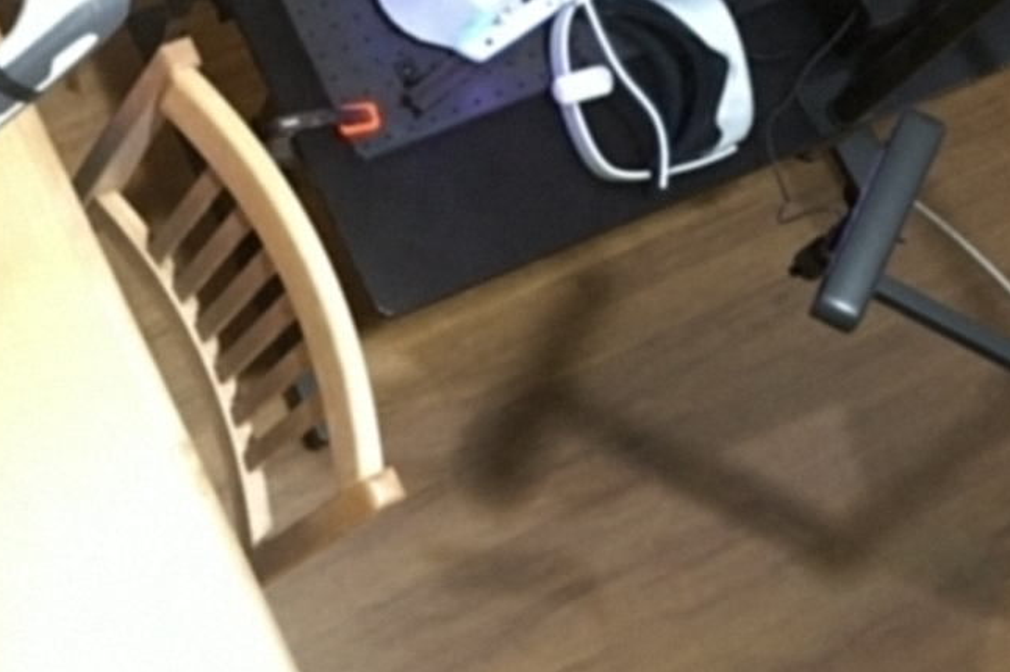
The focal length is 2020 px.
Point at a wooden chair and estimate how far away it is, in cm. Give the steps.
Position in the image: (180, 88)
Opposite edges: (135, 84), (346, 534)
Size in the image = √((346 - 135)² + (534 - 84)²) = 497 px
True size ≈ 46.5 cm
Depth = focal length × true size / size in the image = 2020 × 46.5 / 497 = 189.0 cm
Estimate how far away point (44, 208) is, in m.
1.887
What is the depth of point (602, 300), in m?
2.796
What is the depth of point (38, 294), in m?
1.859
